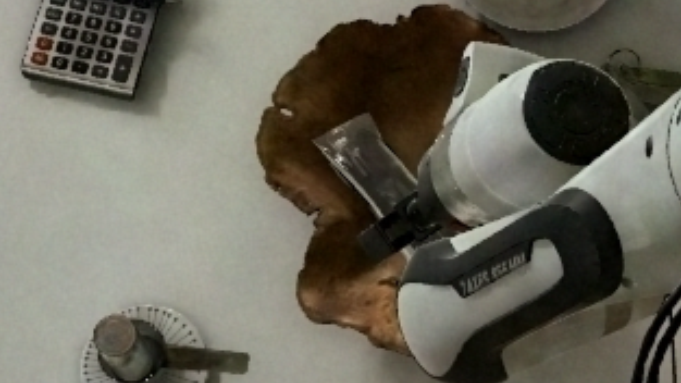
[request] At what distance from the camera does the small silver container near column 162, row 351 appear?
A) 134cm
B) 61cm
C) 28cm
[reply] A
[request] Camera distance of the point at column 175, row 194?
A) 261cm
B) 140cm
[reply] B
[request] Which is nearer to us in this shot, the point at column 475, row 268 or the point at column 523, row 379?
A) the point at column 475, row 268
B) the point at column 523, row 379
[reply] A
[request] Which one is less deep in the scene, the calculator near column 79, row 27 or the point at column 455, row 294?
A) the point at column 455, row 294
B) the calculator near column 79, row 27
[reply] A
